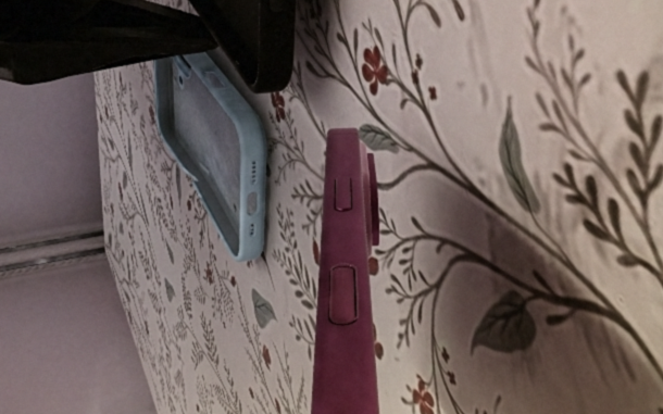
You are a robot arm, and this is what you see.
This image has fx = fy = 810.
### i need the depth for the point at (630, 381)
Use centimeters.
Around 16.7 centimeters.

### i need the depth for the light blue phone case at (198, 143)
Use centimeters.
Around 44.3 centimeters.

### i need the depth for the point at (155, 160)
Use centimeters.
Around 57.3 centimeters.

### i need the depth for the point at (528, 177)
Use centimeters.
Around 18.6 centimeters.

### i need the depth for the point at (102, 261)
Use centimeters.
Around 96.3 centimeters.

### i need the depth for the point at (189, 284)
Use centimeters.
Around 53.8 centimeters.

